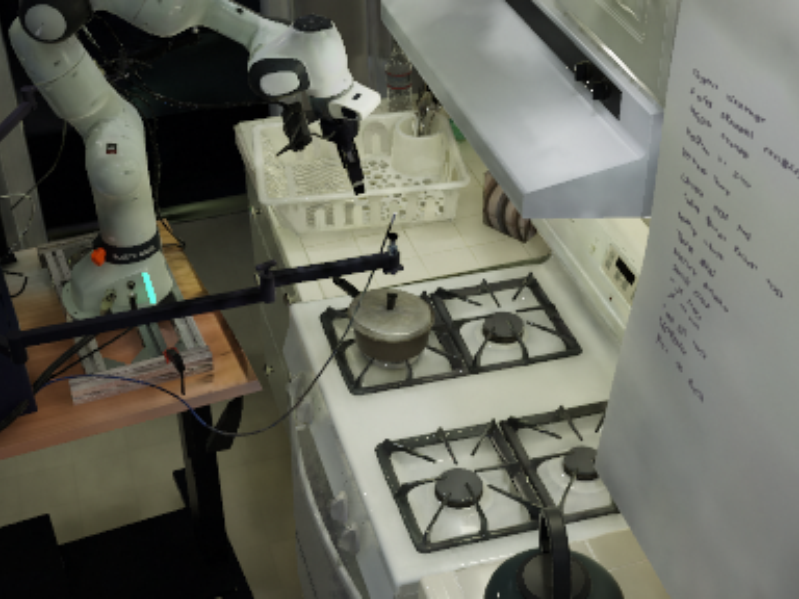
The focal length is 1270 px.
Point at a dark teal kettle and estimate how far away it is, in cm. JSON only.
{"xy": [556, 548], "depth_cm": 174.4}
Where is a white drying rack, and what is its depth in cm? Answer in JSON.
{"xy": [419, 159], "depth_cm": 287.9}
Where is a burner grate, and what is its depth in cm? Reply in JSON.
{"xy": [437, 545], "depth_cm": 201.4}
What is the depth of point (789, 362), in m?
1.330
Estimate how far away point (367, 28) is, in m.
4.152
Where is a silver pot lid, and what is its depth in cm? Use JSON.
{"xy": [385, 310], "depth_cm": 236.2}
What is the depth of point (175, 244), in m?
2.756
